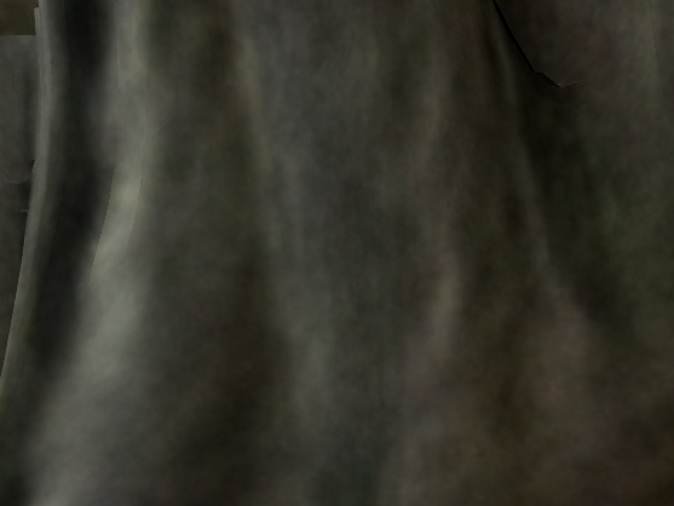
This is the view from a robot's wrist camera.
At what distance from the camera does the point at (426, 385) appear?
It's roughly 143 mm from the lens.
The point at (583, 345) or the point at (102, 243): which one is nearer the camera?
It's the point at (102, 243).
what depth is the point at (107, 469) at
It's about 140 mm away.
Along the viewing direction, how far away is the point at (352, 501)?
That's 149 mm.
So is the point at (321, 247) further from the camera than 96 mm, would you say? True or false?
True.
Depth to the point at (338, 233), please.
Depth: 142 mm.
Tell me the distance between the point at (426, 385) and the point at (338, 233).
It's about 20 mm.
